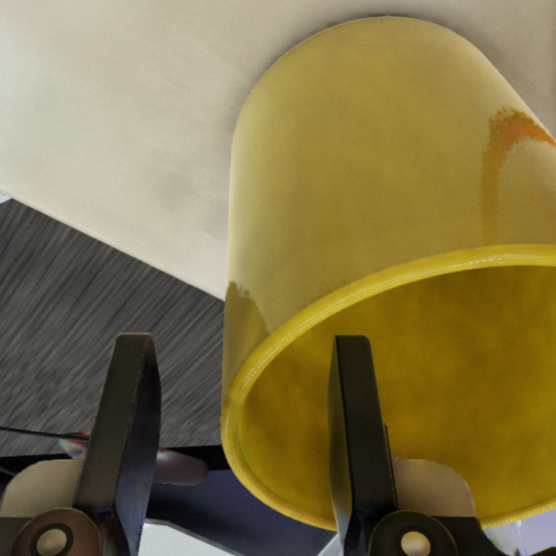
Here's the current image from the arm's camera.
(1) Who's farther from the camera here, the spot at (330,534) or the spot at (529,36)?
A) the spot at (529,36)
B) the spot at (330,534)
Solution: B) the spot at (330,534)
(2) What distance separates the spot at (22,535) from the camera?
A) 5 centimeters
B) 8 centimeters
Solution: B) 8 centimeters
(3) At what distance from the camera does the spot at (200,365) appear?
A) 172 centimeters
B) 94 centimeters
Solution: A) 172 centimeters
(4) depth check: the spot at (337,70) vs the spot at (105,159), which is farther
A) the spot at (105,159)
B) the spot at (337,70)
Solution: A) the spot at (105,159)
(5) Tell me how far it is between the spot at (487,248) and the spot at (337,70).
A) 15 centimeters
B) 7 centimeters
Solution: B) 7 centimeters
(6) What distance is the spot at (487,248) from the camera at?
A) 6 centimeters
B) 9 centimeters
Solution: B) 9 centimeters
